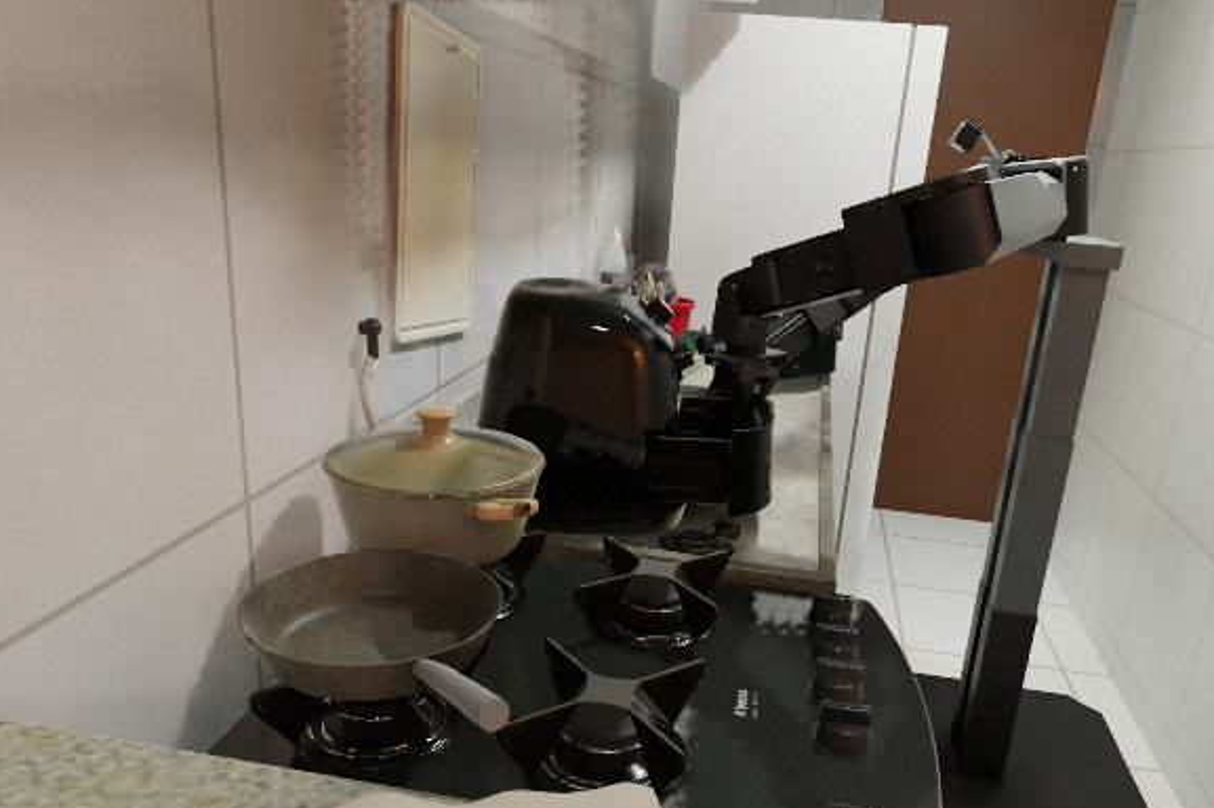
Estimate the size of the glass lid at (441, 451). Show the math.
Actual size ≈ 21.1 cm
Edges: (328, 451), (540, 451)
Size in the image = 540 - 328 = 212 px
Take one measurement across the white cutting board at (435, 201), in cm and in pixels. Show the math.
Actual size ≈ 38.6 cm
Edges: (432, 338), (439, 19)
Size in the image = sqrt((439 - 432)^2 + (338 - 19)^2) = 319 px
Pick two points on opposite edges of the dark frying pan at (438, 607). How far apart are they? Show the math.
Actual size ≈ 19.8 cm
Edges: (242, 597), (481, 646)
Size in the image = sqrt((481 - 242)^2 + (646 - 597)^2) = 244 px
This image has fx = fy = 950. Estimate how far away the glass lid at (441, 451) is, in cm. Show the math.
Distance = focal length * actual size / size in the image = 950 * 21.1 / 212 = 94.6 cm
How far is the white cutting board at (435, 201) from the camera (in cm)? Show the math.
Distance = focal length * actual size / size in the image = 950 * 38.6 / 319 = 115.0 cm
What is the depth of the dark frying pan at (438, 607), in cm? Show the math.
Distance = focal length * actual size / size in the image = 950 * 19.8 / 244 = 77.1 cm
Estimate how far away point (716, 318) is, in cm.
129.1
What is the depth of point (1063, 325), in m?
1.53
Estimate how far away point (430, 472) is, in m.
0.88
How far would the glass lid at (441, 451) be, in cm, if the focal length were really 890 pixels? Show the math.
Distance = focal length * actual size / size in the image = 890 * 21.1 / 212 = 88.6 cm
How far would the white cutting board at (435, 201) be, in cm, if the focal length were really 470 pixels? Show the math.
Distance = focal length * actual size / size in the image = 470 * 38.6 / 319 = 56.9 cm
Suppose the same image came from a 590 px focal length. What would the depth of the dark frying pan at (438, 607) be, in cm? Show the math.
Distance = focal length * actual size / size in the image = 590 * 19.8 / 244 = 47.9 cm
